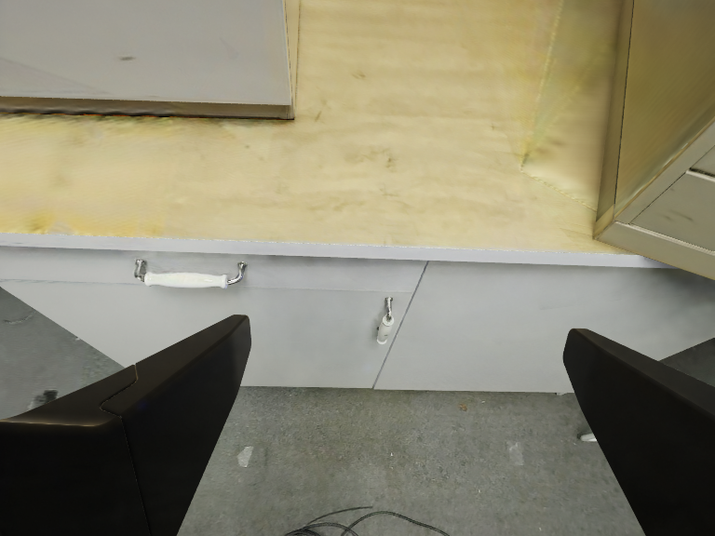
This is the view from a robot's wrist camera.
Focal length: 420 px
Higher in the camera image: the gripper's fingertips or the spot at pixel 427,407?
the gripper's fingertips
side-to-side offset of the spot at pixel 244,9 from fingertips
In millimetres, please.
137 mm left
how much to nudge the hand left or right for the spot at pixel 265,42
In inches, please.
4.9 in left
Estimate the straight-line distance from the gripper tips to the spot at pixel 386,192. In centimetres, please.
40.6 cm
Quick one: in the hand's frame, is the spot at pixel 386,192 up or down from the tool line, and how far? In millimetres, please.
47 mm down
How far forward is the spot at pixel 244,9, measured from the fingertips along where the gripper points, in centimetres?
36.2 cm
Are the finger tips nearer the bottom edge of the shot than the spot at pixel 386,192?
yes
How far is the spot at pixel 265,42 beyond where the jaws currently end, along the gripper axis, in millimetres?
384 mm
